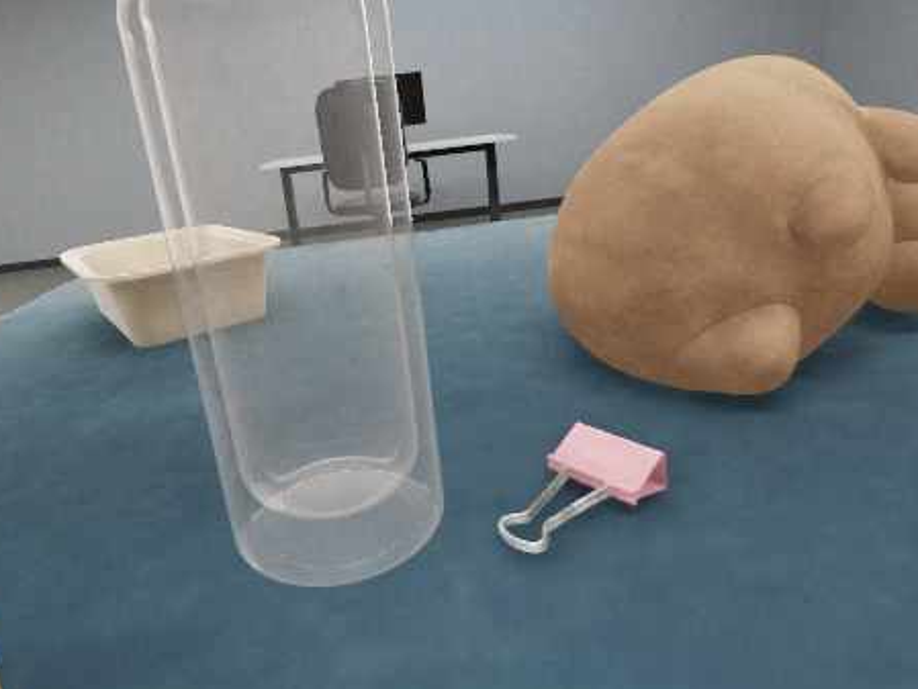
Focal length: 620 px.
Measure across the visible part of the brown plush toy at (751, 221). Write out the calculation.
Real size ≈ 12.5 cm
Edges: (682, 82), (814, 349)
Apparent size = √((814 - 682)² + (349 - 82)²) = 298 px
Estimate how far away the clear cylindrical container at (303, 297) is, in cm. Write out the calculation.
Real size ≈ 6.0 cm
Edges: (163, 233), (406, 185)
Apparent size = √((406 - 163)² + (233 - 185)²) = 248 px
Depth = focal length × real size / apparent size = 620 × 6.0 / 248 = 15.0 cm
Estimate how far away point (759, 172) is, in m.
0.23
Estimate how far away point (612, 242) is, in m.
0.26
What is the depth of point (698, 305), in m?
0.23
